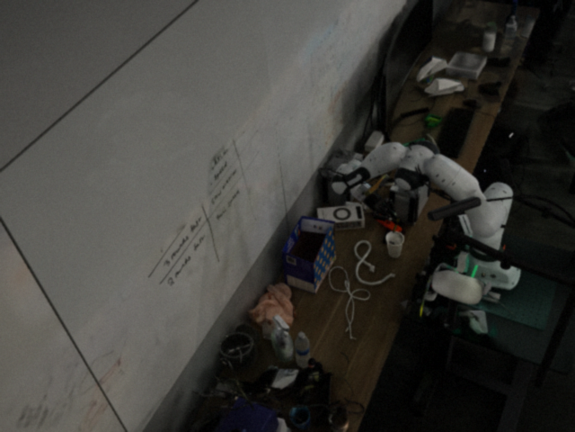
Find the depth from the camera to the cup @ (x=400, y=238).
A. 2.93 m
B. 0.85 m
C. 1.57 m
A
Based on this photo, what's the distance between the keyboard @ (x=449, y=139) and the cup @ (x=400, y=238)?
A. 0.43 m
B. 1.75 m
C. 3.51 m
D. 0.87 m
D
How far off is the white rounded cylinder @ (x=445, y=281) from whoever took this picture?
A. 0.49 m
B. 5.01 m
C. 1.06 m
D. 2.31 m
D
